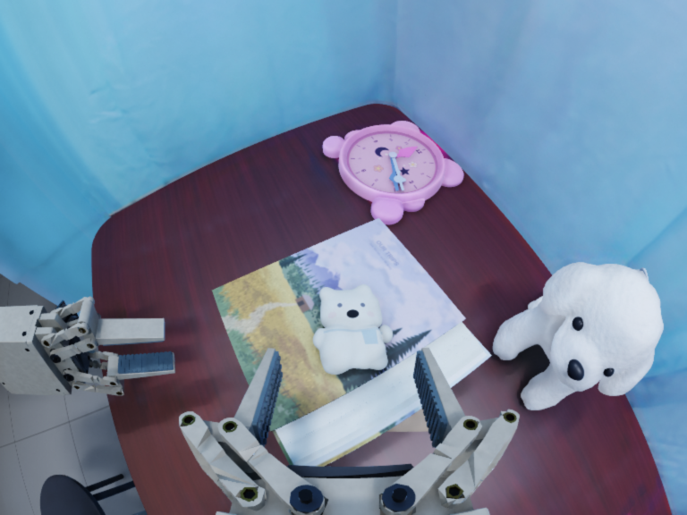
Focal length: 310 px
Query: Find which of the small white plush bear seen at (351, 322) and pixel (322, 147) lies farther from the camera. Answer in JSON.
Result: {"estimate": "pixel (322, 147)"}
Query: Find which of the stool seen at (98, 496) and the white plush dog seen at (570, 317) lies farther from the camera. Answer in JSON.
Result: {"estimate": "stool"}
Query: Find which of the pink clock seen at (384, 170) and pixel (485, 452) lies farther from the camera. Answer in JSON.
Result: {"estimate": "pink clock seen at (384, 170)"}
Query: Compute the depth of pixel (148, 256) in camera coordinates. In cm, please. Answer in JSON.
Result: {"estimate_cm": 39.9}
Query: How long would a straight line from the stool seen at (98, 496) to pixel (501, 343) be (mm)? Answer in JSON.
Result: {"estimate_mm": 1020}
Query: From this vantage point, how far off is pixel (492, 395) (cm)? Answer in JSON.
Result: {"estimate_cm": 30.1}
